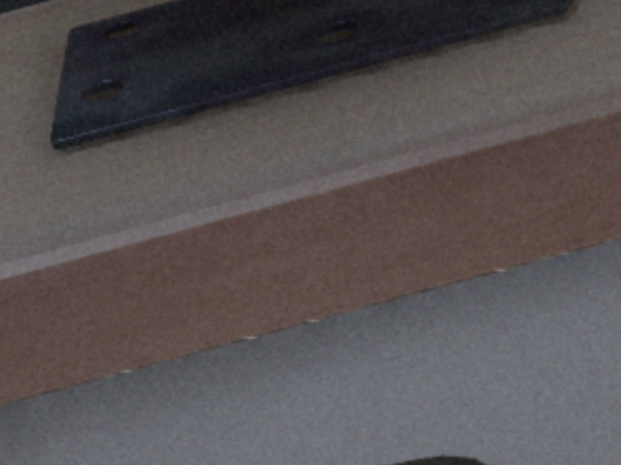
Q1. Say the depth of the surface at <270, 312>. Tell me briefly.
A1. About 0.160 m.

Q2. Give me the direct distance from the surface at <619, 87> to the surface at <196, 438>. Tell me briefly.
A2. About 0.059 m, straight-line.

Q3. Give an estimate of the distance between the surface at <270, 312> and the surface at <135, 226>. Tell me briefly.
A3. Around 0.017 m, point to point.

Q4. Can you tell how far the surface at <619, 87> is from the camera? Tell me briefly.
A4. Depth: 0.158 m.

